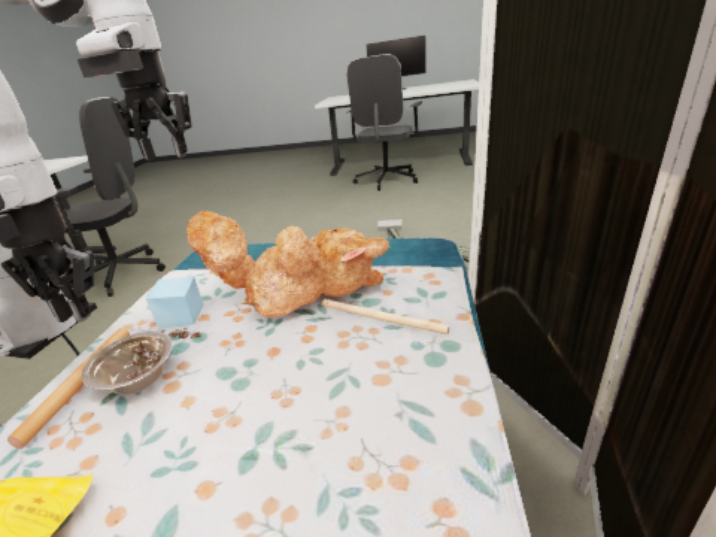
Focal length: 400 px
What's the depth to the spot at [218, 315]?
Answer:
Looks like 761 mm.
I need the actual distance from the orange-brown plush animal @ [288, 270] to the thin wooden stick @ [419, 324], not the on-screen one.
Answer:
Just about 237 mm.
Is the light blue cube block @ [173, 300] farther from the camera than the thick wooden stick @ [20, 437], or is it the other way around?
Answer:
The light blue cube block is the farther one.
